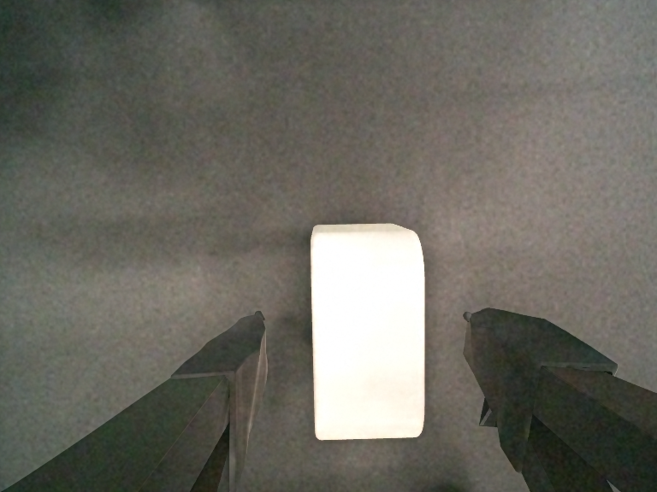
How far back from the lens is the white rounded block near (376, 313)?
About 84 millimetres.

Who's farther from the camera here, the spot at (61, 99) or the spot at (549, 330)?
The spot at (61, 99).

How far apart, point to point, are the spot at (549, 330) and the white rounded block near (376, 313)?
About 32 millimetres.

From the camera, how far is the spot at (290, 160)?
About 126 millimetres.

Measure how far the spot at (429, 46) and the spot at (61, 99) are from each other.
About 98 millimetres.

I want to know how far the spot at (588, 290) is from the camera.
About 130 millimetres.

